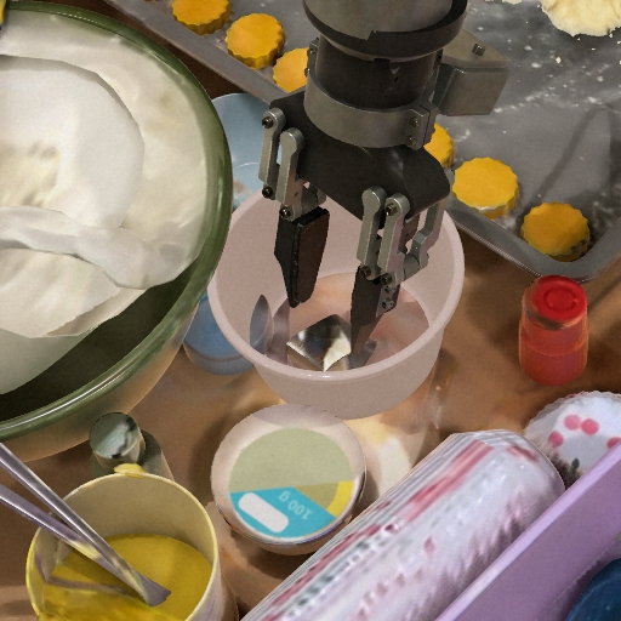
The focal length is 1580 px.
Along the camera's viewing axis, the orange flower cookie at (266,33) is nine hundred sixty-one millimetres out.
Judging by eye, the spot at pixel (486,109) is seven hundred thirty-six millimetres from the camera.
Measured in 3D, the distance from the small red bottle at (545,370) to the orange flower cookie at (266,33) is two hundred eighty-eight millimetres.
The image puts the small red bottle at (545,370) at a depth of eight hundred thirteen millimetres.
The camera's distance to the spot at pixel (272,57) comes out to nine hundred fifty-nine millimetres.
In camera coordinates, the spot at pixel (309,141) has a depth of seven hundred twenty-two millimetres.
